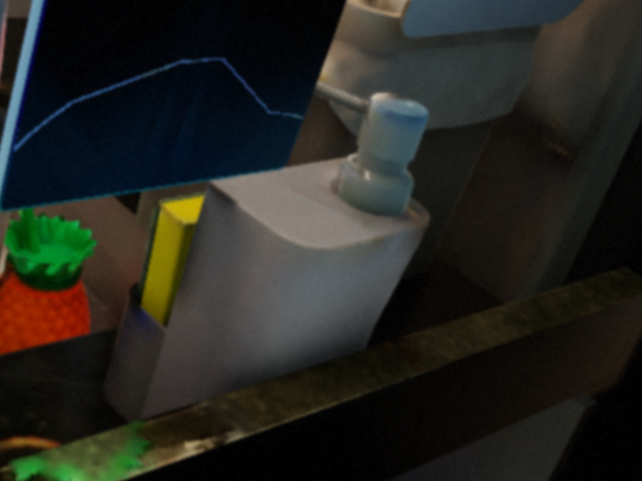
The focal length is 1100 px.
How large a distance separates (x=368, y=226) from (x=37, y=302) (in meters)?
0.32

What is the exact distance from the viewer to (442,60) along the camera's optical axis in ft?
2.11

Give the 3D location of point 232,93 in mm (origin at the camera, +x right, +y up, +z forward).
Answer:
(-28, 47, 346)

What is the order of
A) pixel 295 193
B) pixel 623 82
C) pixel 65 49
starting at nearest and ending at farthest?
pixel 65 49 < pixel 295 193 < pixel 623 82

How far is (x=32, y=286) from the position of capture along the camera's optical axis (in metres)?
0.73

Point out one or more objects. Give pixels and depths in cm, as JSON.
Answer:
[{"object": "dark rectangular panel", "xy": [161, 5], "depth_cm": 30.5}]

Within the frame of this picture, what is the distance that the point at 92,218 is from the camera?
0.84 m

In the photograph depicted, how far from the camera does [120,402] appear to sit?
1.855 feet

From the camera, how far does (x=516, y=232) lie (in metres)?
0.80

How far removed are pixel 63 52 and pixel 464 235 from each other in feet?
1.88

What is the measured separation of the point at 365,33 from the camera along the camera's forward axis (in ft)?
1.94

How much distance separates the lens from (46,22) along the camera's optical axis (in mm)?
280

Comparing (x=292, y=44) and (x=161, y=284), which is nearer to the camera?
(x=292, y=44)

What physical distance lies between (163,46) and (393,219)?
22.6cm

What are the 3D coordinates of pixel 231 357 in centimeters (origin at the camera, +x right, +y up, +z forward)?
(-4.2, -5.4, 50.7)

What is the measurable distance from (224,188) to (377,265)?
8.1 cm

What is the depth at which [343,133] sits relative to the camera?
0.62 meters
